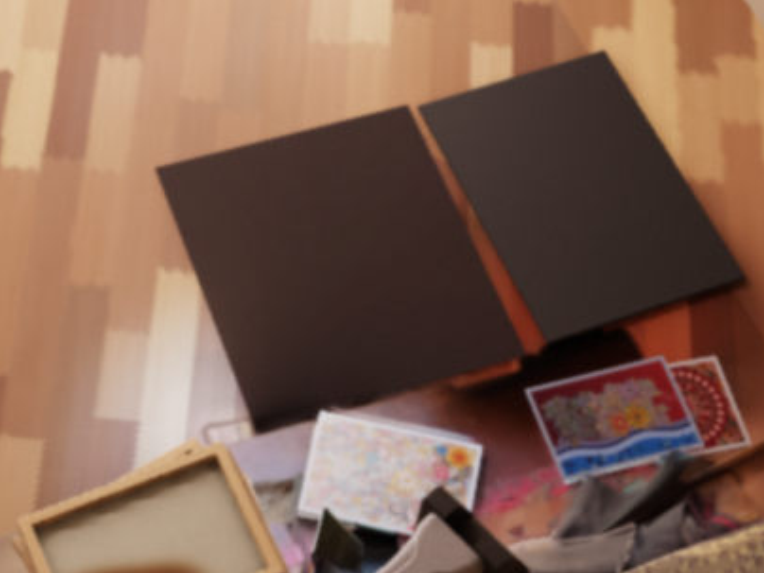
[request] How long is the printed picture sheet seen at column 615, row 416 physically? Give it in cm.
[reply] approximately 24 centimeters
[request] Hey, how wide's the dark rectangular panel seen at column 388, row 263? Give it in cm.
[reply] approximately 35 centimeters
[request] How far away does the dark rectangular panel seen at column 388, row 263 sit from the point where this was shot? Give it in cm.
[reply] approximately 260 centimeters
